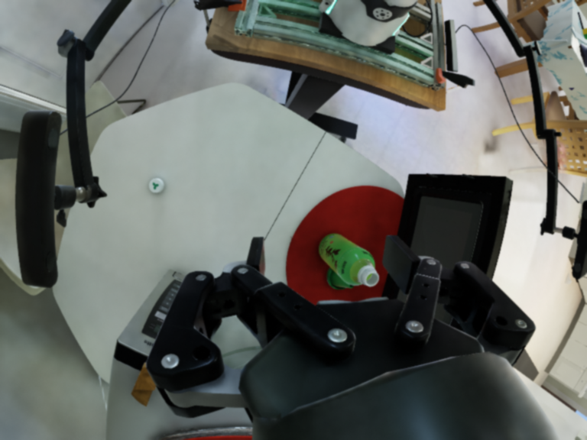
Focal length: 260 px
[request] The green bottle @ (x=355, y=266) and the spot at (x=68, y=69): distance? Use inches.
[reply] Straight line: 20.9in.
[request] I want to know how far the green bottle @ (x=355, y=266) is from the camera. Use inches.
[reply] Maybe 16.5in.
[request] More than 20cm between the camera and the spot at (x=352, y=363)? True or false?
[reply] False
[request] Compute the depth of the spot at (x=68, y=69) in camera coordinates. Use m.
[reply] It's about 0.223m away.
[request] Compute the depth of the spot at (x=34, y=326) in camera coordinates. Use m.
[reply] Around 0.499m.
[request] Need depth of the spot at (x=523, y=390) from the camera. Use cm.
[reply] Somewhere near 3.1cm.
